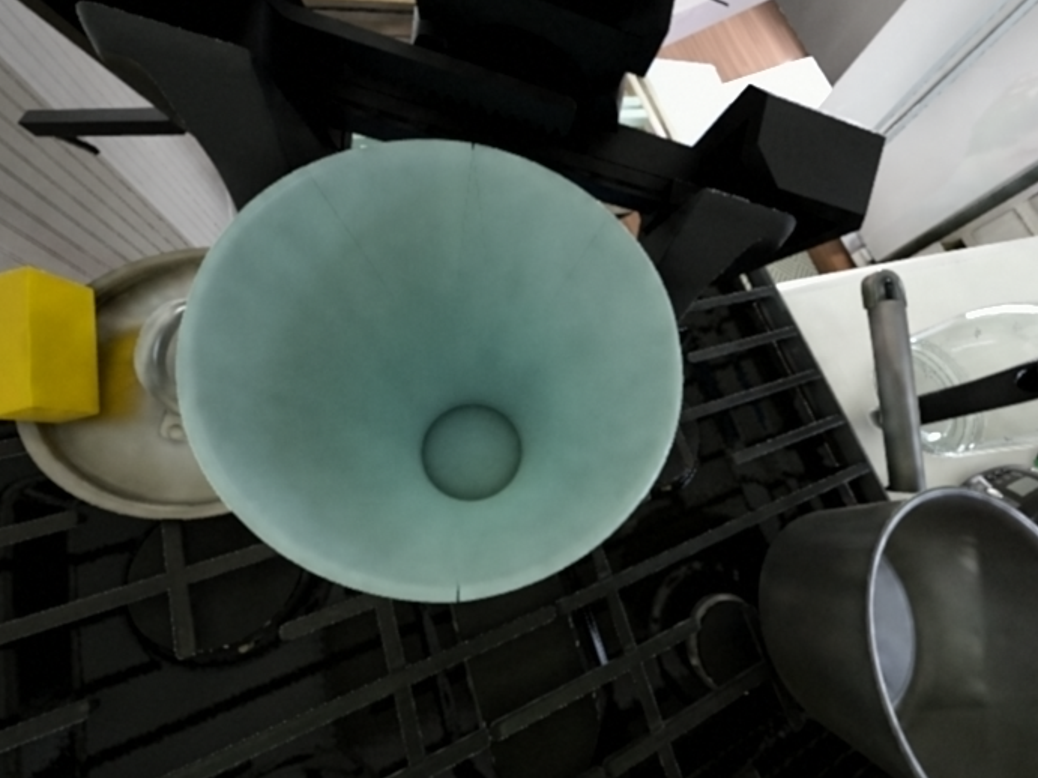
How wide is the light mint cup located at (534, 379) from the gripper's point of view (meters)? 0.086
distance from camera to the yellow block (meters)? 0.185
